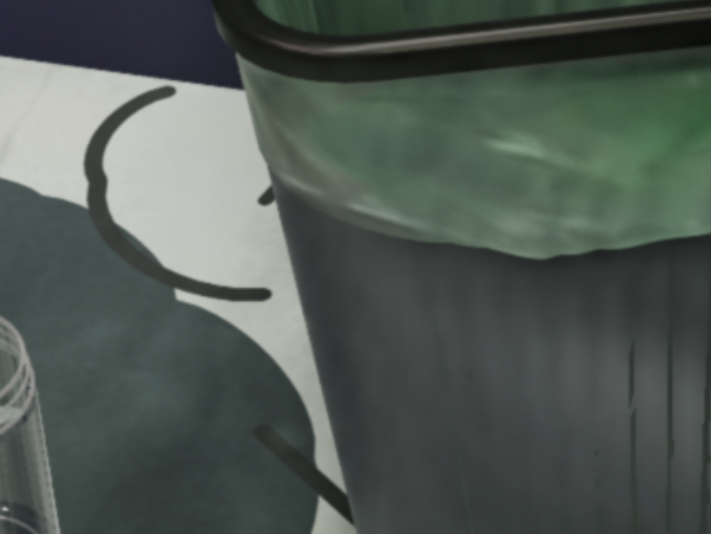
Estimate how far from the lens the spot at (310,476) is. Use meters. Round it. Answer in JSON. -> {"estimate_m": 1.5}
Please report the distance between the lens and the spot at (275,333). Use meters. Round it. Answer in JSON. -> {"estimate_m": 1.6}
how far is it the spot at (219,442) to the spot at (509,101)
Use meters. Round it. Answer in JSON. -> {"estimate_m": 0.3}
